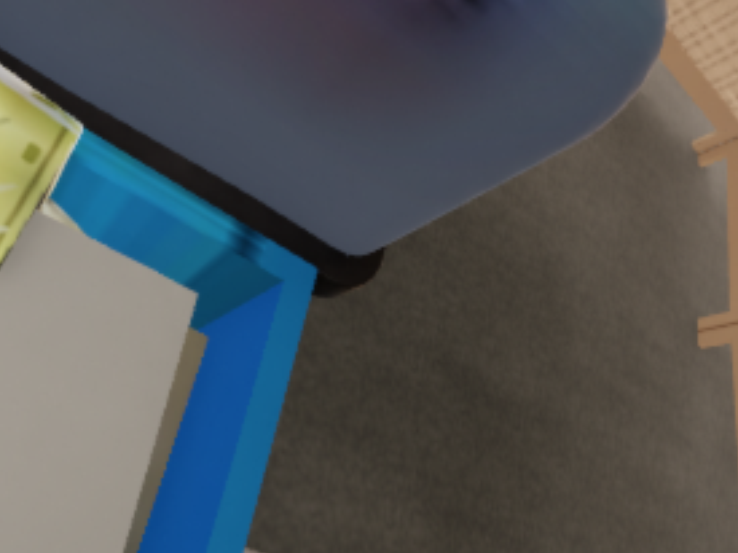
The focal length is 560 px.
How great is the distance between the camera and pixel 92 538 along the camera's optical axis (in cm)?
23.7

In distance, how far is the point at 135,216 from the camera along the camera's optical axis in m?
0.353

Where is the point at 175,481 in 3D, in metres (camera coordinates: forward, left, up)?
(0.354, 0.134, -0.143)

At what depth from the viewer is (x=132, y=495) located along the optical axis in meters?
0.259

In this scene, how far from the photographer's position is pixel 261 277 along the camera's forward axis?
0.398 meters

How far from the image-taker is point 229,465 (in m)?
0.320

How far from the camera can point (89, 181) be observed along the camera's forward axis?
1.078 feet

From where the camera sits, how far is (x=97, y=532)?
0.240m

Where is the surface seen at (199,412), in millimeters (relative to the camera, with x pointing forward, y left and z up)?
(383, 124, -99)

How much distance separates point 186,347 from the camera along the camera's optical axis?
1.353 feet

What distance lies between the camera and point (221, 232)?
375 mm

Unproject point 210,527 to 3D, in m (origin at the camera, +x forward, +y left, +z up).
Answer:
(0.298, 0.092, -0.147)
